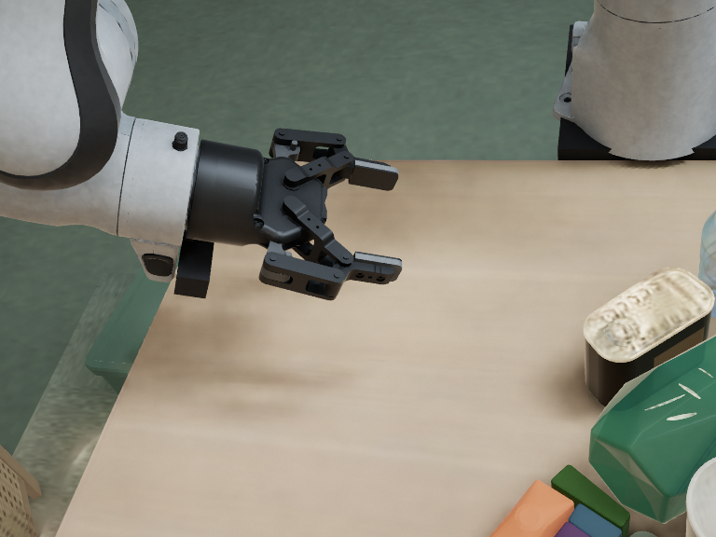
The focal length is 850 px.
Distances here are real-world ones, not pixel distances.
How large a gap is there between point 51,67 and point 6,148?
0.172 feet

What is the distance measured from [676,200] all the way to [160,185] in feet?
1.513

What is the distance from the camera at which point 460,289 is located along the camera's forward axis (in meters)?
0.755

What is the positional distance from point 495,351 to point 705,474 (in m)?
0.210

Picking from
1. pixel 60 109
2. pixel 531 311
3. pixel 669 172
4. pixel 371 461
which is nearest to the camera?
pixel 60 109

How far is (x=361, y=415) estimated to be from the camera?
691 mm

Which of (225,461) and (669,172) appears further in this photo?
(669,172)

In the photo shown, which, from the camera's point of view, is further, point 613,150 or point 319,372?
point 613,150

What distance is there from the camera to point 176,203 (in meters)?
0.597

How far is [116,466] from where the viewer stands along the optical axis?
2.312 ft

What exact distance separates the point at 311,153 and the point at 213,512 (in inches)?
11.57

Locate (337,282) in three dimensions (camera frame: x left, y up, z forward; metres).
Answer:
(0.014, -0.010, 0.610)

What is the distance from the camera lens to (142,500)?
0.679m

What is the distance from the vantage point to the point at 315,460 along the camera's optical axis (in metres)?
0.672

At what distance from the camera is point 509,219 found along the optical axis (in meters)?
0.797

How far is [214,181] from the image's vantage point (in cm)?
60.6

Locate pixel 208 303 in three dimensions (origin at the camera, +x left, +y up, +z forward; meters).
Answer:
(0.141, -0.033, 0.803)

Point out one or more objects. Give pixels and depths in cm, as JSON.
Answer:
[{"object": "green spray bottle", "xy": [646, 463], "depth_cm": 53.9}]
